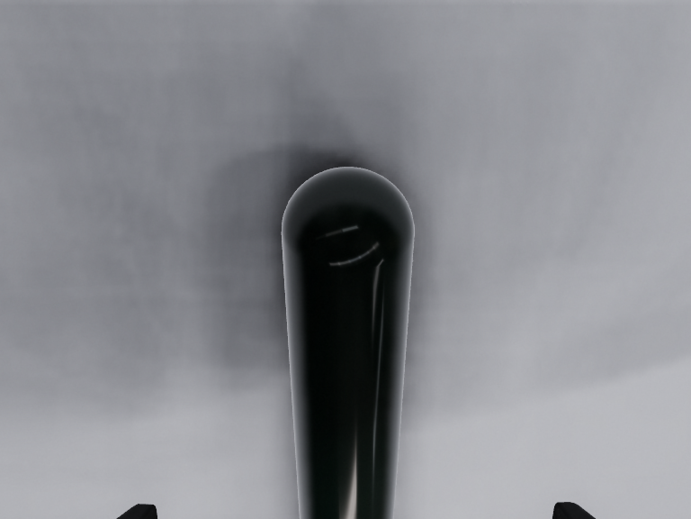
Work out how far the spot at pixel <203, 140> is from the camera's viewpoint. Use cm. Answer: I'd say 9.6 cm.
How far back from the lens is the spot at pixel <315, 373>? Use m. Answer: Roughly 0.098 m.
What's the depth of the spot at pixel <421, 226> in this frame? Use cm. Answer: It's 10.4 cm away.
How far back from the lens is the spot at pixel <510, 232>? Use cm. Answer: Depth: 10.4 cm.
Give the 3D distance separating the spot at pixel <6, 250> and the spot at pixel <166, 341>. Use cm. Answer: My estimate is 2.8 cm.
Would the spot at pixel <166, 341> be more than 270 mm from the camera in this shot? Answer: no
